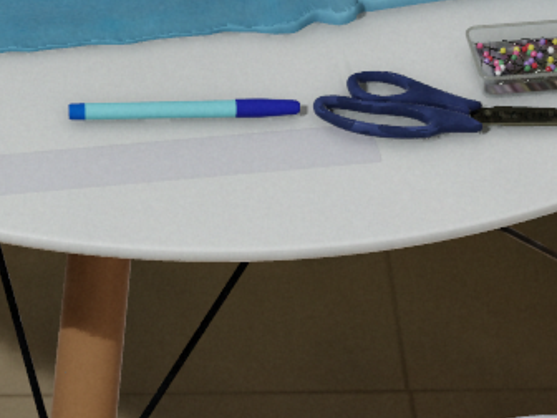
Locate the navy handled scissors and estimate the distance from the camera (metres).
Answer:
(456,108), 3.100 metres

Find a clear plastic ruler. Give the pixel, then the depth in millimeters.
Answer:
[111,166], 3052 millimeters

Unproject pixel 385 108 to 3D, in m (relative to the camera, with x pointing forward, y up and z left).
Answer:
(3.098, 0.061, -0.065)

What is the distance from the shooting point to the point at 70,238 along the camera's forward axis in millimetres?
3005

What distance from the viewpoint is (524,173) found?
10.076ft

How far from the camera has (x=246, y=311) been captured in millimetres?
4152

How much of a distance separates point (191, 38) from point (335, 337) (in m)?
1.006

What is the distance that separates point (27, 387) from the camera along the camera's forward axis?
13.336 feet

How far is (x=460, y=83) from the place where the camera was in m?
3.134

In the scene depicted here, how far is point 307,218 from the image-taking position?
9.939 ft

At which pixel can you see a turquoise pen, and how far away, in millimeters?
(161,106), 3085 millimeters

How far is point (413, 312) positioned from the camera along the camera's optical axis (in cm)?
416.2

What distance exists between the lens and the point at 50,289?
4.158 metres

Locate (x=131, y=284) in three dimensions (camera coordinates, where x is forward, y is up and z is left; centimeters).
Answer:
(416.9, -6.2, 12.0)
